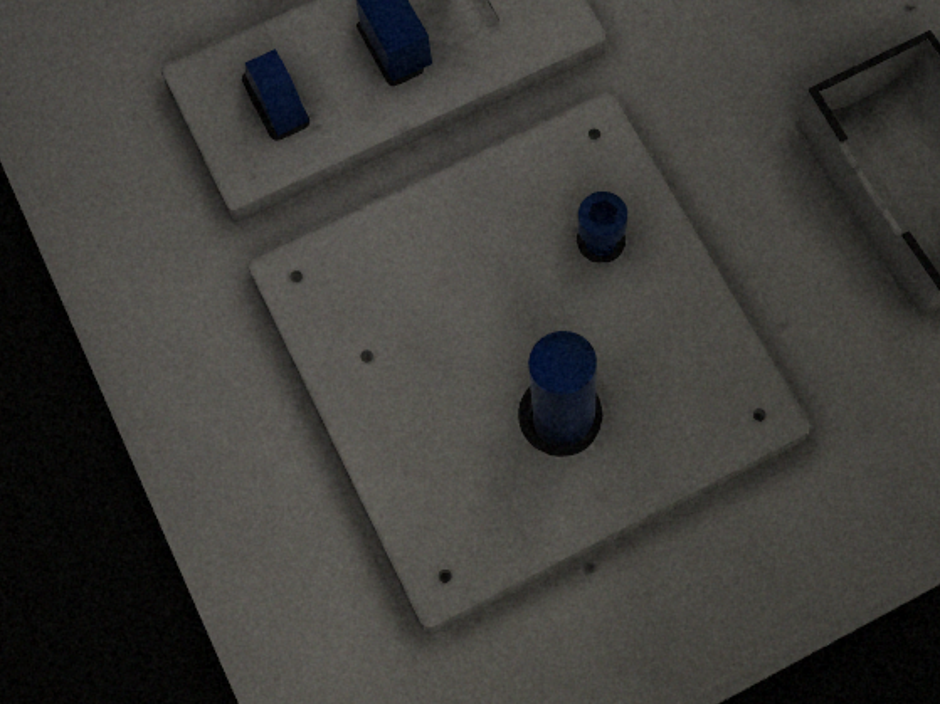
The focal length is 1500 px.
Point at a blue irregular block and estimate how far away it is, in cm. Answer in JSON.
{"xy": [409, 39], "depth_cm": 40.7}
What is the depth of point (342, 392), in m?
0.390
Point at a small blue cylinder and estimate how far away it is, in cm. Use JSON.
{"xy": [606, 220], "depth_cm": 39.0}
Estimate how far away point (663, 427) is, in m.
0.385
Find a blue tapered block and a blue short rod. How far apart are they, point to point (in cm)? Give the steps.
Blue tapered block: at (273, 69), depth ≈ 40.4 cm
Blue short rod: at (557, 380), depth ≈ 34.7 cm
Offset across the image ≈ 11.2 cm
Depth offset = 40.4 − 34.7 = 5.7 cm
Straight-line distance = √(offset across the image² + depth offset²) = √(11.2² + 5.7²) = 12.6 cm
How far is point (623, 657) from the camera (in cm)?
37.4
